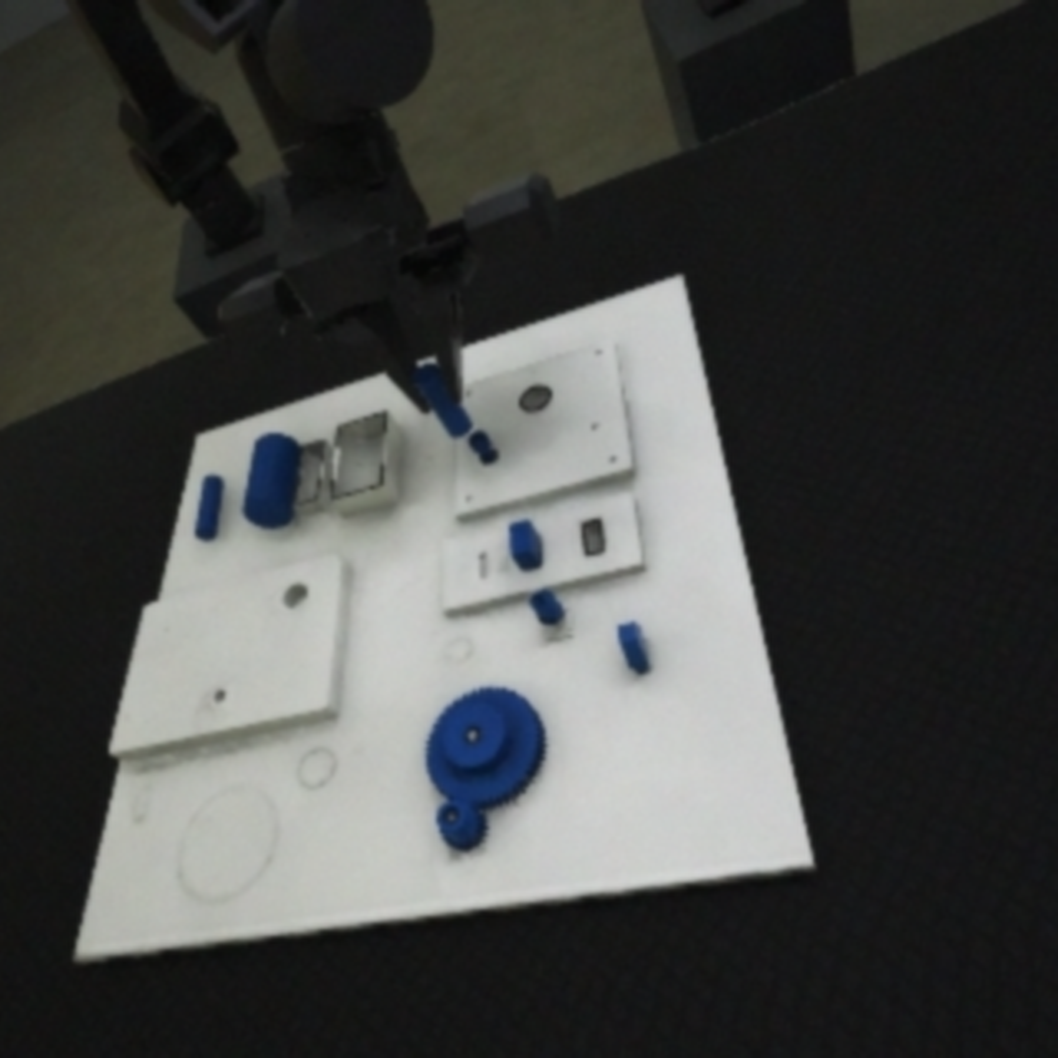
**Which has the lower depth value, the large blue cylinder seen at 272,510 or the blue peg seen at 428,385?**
The blue peg.

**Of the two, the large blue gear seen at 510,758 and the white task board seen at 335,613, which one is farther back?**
The white task board.

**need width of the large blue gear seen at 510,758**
6.1 cm.

